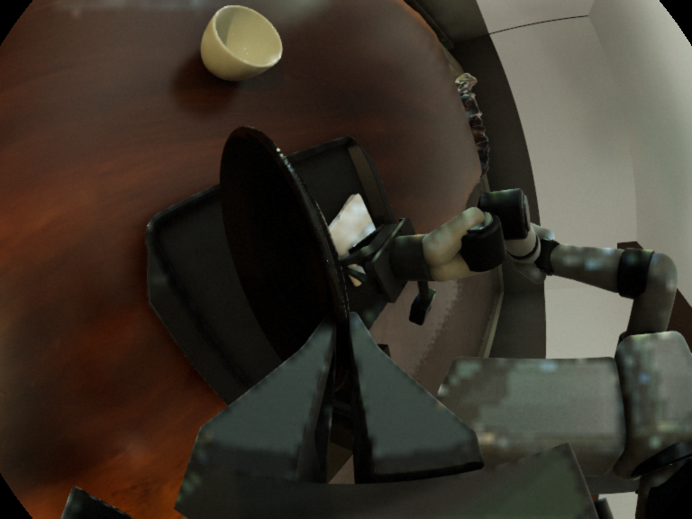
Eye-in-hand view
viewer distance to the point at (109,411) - 7 in
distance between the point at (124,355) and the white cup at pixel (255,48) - 15 in
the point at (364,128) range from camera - 21 in
